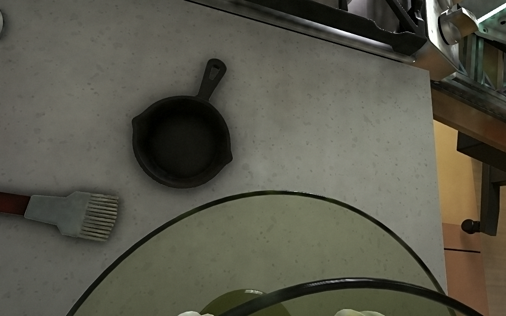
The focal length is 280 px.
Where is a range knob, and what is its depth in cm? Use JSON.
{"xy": [452, 27], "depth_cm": 41.1}
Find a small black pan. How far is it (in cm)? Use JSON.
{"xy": [201, 140], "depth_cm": 29.9}
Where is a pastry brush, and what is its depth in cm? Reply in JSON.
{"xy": [49, 208], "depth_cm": 24.1}
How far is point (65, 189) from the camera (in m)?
0.257
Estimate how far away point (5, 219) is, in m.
0.240
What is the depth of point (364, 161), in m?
0.353
